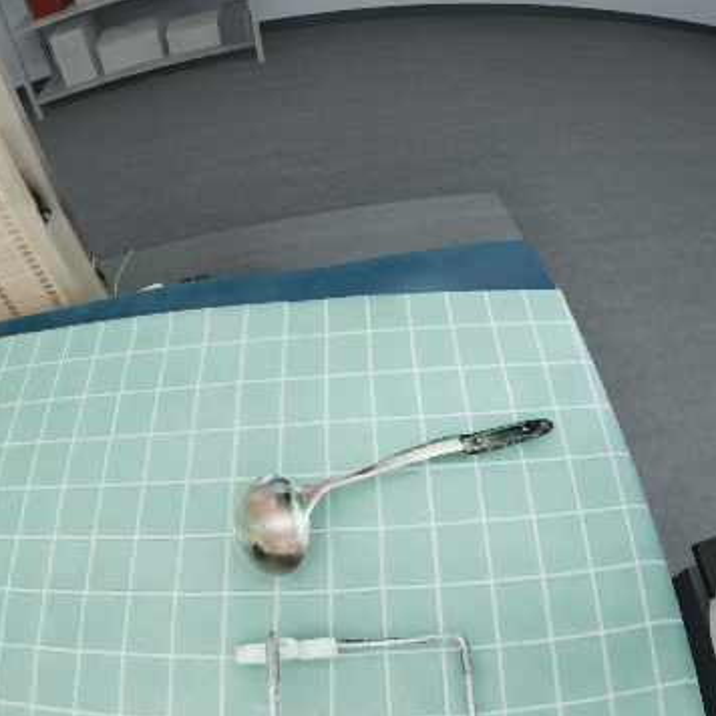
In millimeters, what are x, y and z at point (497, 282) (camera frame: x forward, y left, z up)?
(565, -139, 77)

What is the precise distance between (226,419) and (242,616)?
0.169 meters

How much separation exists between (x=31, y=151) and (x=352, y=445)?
408 millimetres

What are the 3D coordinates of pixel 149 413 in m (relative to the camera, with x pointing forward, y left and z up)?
(0.486, 0.183, -0.046)

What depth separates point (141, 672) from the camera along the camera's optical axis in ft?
1.139

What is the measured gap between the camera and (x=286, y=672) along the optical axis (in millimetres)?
348

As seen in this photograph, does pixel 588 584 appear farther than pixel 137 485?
No

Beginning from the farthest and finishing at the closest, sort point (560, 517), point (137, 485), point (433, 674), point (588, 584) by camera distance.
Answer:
point (137, 485) → point (560, 517) → point (588, 584) → point (433, 674)

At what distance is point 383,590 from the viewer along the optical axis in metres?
0.382

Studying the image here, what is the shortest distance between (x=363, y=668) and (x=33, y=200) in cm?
53.0

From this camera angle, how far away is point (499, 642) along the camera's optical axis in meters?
0.354

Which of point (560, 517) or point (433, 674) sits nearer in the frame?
point (433, 674)

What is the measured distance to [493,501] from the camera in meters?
0.421

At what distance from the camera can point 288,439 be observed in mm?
463

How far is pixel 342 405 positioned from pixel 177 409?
0.474 ft

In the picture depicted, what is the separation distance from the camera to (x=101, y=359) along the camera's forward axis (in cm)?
53.0

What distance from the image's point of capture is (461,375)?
495 millimetres
